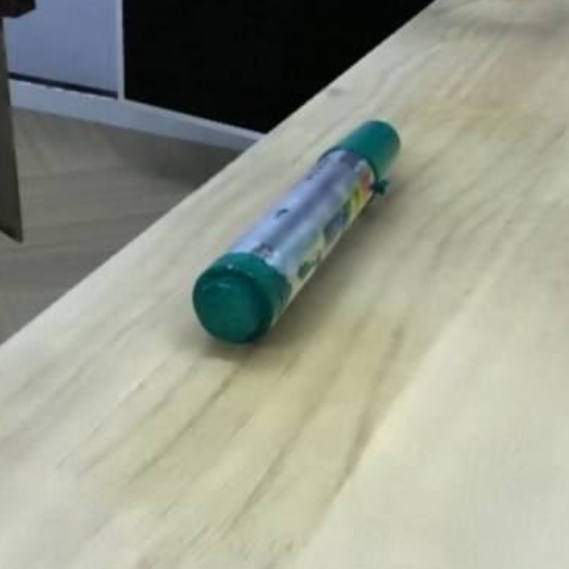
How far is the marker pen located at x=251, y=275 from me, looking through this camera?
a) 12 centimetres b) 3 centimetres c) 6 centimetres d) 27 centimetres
d) 27 centimetres
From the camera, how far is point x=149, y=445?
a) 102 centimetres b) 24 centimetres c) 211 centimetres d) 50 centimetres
b) 24 centimetres
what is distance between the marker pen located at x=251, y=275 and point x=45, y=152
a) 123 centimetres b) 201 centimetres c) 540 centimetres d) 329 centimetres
b) 201 centimetres
